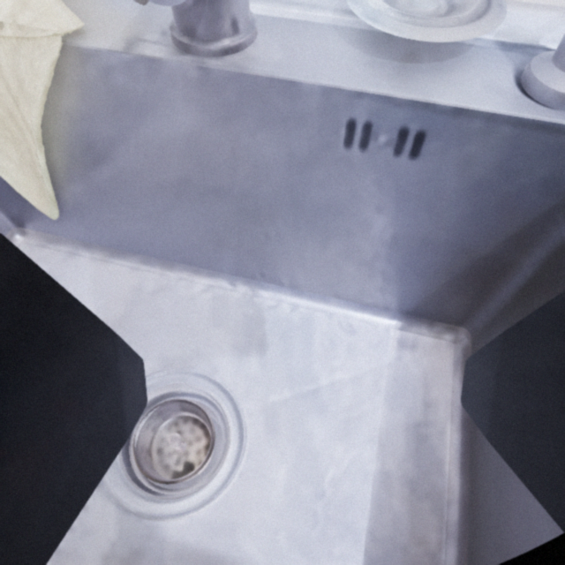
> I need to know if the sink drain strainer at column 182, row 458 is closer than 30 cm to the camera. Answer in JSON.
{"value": false}
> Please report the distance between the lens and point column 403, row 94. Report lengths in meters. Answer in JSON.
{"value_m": 0.220}
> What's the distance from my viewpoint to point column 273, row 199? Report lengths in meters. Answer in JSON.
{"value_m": 0.304}
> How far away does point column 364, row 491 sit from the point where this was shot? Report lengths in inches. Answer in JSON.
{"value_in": 12.4}
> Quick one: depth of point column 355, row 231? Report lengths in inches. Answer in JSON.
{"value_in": 12.2}
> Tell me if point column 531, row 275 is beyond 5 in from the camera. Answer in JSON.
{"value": true}
